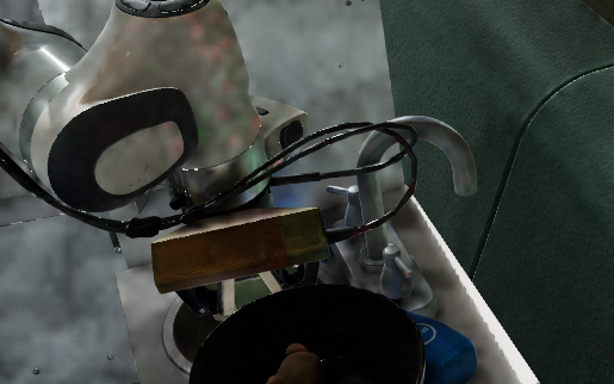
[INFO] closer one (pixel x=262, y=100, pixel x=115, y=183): Pixel x=115, y=183
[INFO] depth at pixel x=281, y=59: 97.2 cm
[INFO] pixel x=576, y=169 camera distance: 126.1 cm
